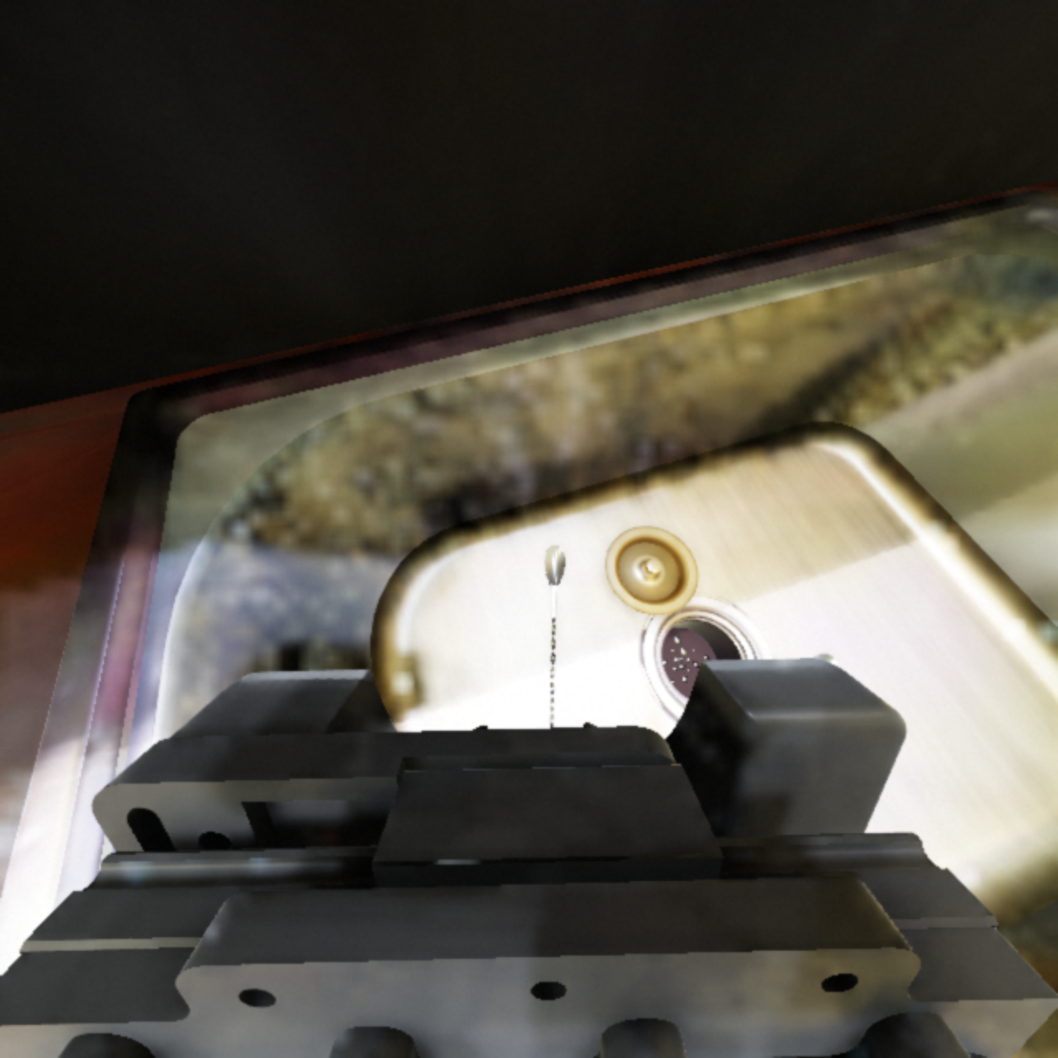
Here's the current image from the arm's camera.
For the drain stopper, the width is 8 centimeters.
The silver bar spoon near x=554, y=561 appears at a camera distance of 31 centimeters.
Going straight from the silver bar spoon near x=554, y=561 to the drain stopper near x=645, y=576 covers 8 centimeters.
